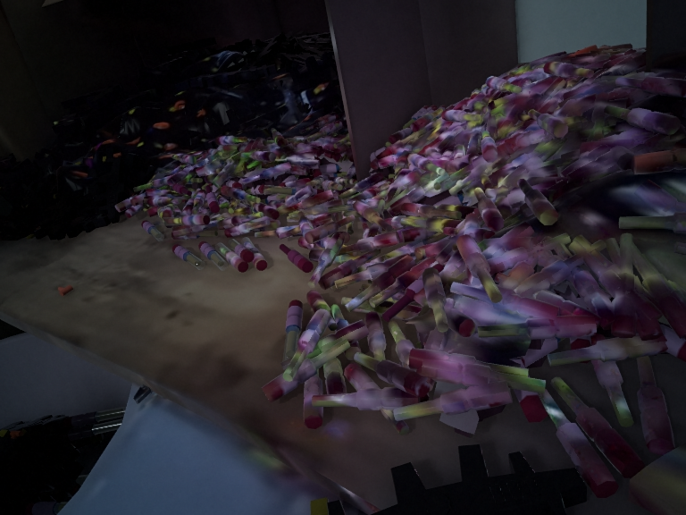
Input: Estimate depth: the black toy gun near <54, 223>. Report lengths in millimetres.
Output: 627
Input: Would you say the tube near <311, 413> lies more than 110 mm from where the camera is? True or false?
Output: True.
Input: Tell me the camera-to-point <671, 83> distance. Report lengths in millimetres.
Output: 320
